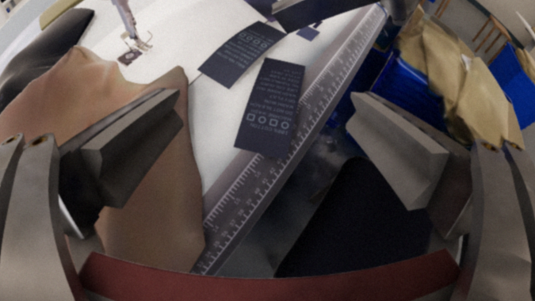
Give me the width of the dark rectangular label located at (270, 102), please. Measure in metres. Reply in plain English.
0.040 metres or so.

